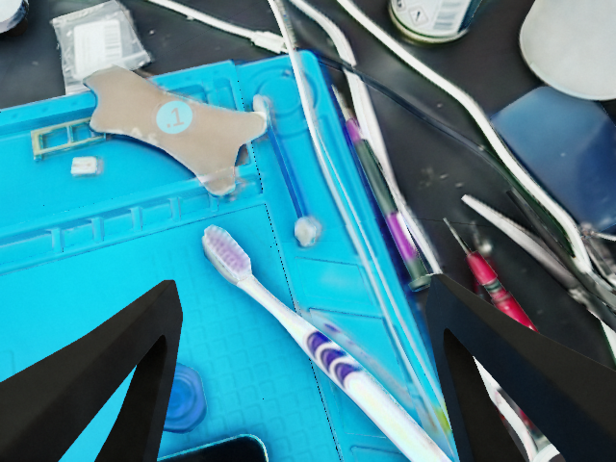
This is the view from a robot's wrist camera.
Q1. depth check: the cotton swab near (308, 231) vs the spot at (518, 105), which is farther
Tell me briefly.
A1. The spot at (518, 105) is the more distant one.

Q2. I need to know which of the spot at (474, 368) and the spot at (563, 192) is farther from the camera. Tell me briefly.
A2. I think the spot at (563, 192).

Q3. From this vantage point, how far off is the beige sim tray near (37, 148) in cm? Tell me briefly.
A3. Roughly 21.1 centimetres from the viewpoint.

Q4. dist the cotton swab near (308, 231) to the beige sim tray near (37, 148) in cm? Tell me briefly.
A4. About 14.3 centimetres apart.

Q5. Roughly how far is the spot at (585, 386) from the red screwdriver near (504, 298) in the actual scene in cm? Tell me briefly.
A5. ~13.7 centimetres

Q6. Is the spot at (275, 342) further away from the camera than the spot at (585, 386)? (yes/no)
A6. Yes.

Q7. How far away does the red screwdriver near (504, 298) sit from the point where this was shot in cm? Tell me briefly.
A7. Estimated at 18.9 centimetres.

